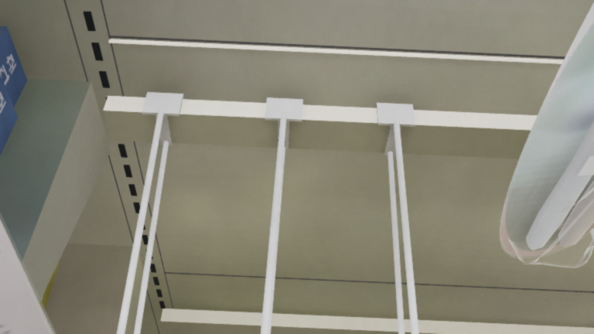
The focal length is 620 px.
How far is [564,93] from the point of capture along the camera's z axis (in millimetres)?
208

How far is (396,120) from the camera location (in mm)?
435

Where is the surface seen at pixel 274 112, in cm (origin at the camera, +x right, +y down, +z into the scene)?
(-1.6, -3.8, 43.8)

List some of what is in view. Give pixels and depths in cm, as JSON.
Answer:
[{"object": "white hook", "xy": [162, 107], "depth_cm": 43.8}]

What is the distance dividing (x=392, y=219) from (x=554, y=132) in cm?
20.4

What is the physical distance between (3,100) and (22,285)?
0.993ft

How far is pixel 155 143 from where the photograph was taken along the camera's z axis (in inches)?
16.27

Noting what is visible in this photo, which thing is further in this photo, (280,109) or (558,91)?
(280,109)

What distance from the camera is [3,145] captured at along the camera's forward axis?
16.16 inches

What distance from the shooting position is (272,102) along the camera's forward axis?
445mm

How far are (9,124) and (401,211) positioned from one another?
26.5 cm

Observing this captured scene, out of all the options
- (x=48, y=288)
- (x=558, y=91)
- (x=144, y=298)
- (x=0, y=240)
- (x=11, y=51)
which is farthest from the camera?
(x=48, y=288)

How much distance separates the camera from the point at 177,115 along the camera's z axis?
0.43 m

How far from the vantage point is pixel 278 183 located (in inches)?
15.50

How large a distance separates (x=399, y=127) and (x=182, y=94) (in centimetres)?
15.6

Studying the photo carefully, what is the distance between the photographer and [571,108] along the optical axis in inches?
8.46

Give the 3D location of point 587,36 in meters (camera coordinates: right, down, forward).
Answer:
(0.088, -0.039, 0.189)

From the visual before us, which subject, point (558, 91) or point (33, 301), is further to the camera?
point (558, 91)
